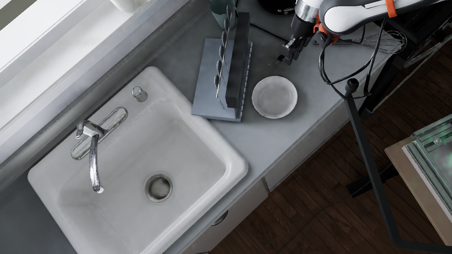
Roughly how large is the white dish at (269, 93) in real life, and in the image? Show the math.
True size ≈ 15.4 cm
Edges: (252, 97), (297, 97)
Size in the image = 297 − 252 = 45 px
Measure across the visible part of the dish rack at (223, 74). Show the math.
True size ≈ 17.8 cm
Edges: (201, 58), (248, 67)
Size in the image = √((248 − 201)² + (67 − 58)²) = 48 px
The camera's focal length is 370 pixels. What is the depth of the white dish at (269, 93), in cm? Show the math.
Distance from the camera = focal length × true size / size in the image = 370 × 15.4 / 45 = 126.6 cm
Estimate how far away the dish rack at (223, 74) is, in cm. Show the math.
Distance from the camera = focal length × true size / size in the image = 370 × 17.8 / 48 = 137.2 cm
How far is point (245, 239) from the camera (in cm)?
204.8
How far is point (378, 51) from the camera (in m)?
1.29
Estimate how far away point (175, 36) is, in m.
1.43
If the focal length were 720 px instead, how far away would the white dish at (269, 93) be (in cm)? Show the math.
Distance from the camera = focal length × true size / size in the image = 720 × 15.4 / 45 = 246.4 cm
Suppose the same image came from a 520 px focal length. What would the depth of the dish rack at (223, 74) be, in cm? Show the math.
Distance from the camera = focal length × true size / size in the image = 520 × 17.8 / 48 = 192.8 cm
